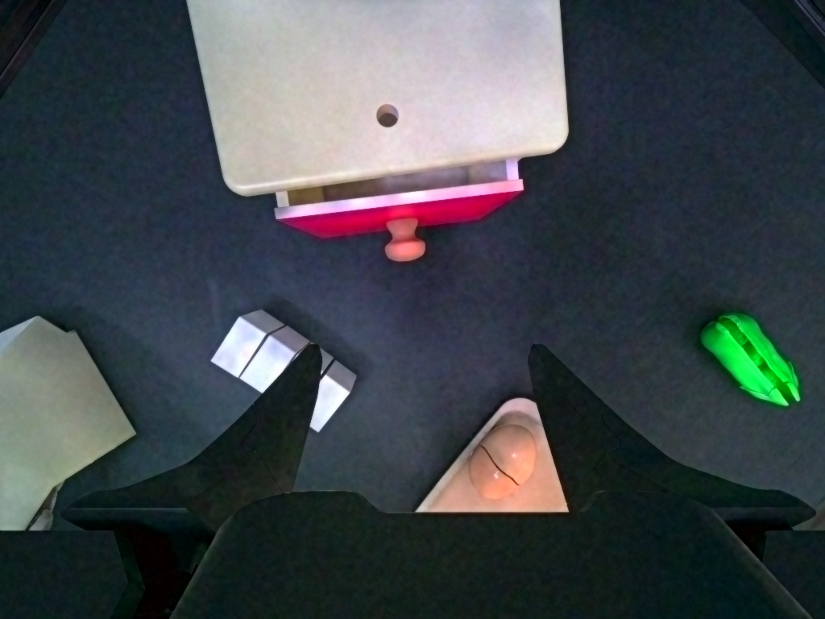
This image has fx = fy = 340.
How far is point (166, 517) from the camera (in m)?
0.071
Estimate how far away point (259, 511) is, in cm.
2.7
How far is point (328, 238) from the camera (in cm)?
25.8
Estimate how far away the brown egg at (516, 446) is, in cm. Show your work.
Real size ≈ 3.7 cm
Endpoints: (497, 466), (531, 432)
Apparent size = √((531 - 497)² + (466 - 432)²) = 48 px
Depth = focal length · real size / apparent size = 340 · 3.7 / 48 = 26.2 cm
